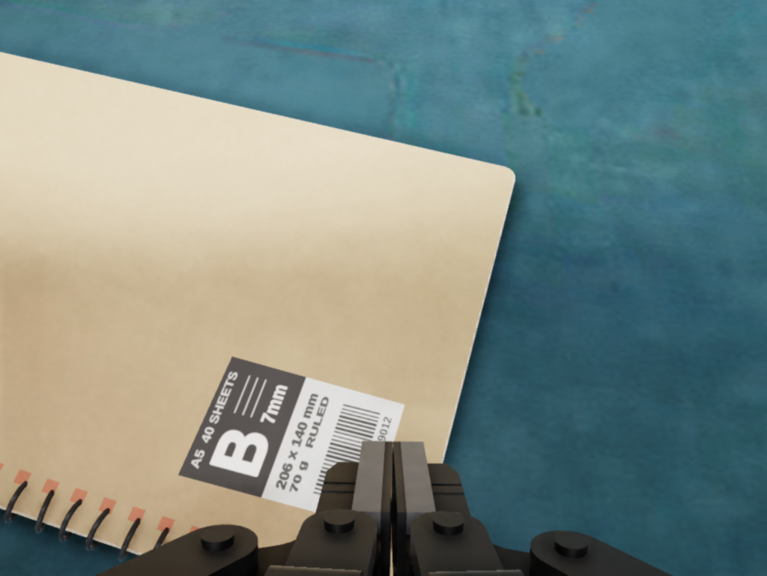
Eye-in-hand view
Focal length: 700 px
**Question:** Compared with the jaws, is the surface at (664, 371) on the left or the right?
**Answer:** right

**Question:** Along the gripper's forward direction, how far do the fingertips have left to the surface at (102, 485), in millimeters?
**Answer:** approx. 37 millimeters

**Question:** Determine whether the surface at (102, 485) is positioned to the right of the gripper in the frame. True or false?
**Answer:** false

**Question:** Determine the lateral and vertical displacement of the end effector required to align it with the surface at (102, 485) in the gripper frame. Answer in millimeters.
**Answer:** left 78 millimeters, down 14 millimeters

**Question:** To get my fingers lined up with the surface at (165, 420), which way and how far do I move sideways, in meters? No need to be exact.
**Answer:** left 0.06 meters

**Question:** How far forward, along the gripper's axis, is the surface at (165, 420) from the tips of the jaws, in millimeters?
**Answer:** approx. 47 millimeters

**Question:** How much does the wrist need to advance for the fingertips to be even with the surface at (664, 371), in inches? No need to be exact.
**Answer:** approx. 3 inches

